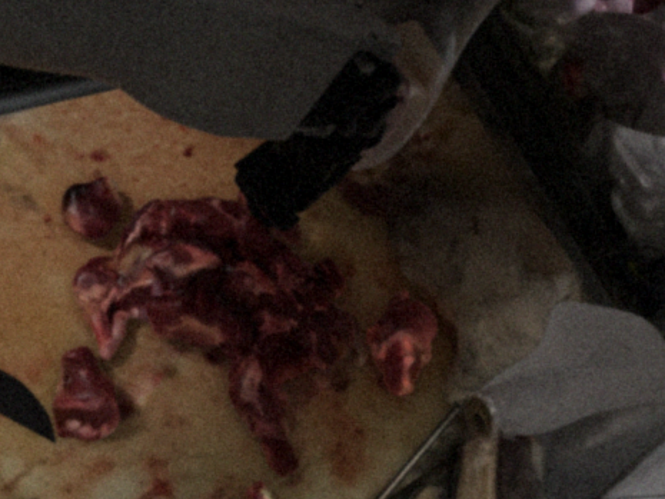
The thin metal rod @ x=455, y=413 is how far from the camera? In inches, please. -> 25.5 inches
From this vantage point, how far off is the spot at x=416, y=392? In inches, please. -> 25.9 inches
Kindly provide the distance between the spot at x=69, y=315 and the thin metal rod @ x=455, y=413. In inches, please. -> 14.9 inches
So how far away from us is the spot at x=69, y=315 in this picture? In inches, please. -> 22.6 inches
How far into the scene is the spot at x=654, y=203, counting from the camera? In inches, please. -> 35.4 inches
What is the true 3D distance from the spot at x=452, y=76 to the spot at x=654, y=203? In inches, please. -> 13.7 inches
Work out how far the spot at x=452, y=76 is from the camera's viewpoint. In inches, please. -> 33.5 inches
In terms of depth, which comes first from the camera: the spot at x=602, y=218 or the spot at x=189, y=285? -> the spot at x=189, y=285
